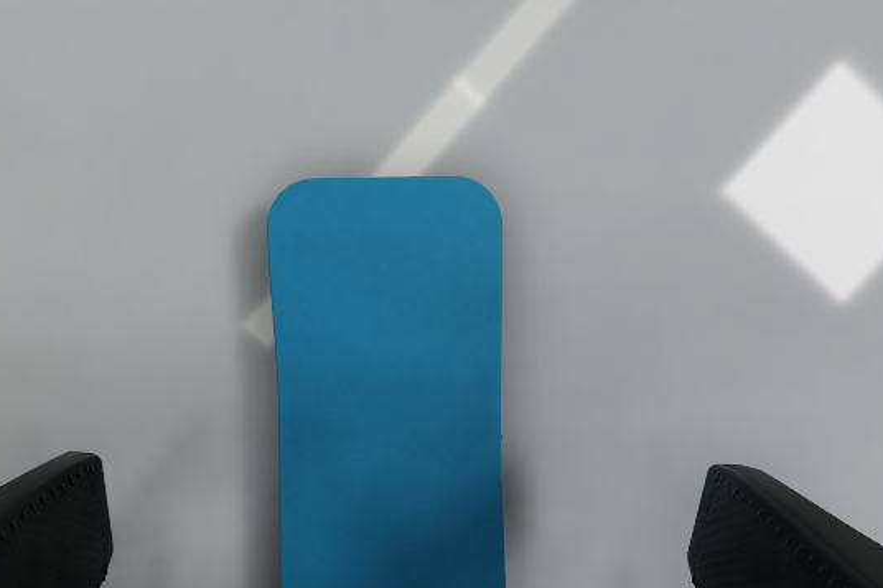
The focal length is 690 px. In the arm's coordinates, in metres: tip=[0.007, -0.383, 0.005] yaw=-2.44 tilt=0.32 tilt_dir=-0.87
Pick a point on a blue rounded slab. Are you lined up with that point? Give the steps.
Blue rounded slab: pixel (417, 274)
Spot straight below the gripper: (401, 462)
Error right in the image ≈ 0.002 m
Error up in the image ≈ 0.040 m
Image right, in the arm's axes = (cos(yaw), sin(yaw)) = (cos(-2.44), sin(-2.44)) = (-0.764, -0.645)
Image up, in the arm's axes = (-sin(yaw), cos(yaw)) = (0.645, -0.764)
Move = error right · image right + error up · image up = 0.002 · (-0.764, -0.645) + 0.040 · (0.645, -0.764) = (0.024, -0.032) m
New position = tip + move = (0.007, -0.383) + (0.024, -0.032) = (0.031, -0.415) m
Length of the move = √(0.024² + (-0.032)²) = 0.040 m
Lined up (within 0.02 m)? 0.040 ≥ 0.02, so no
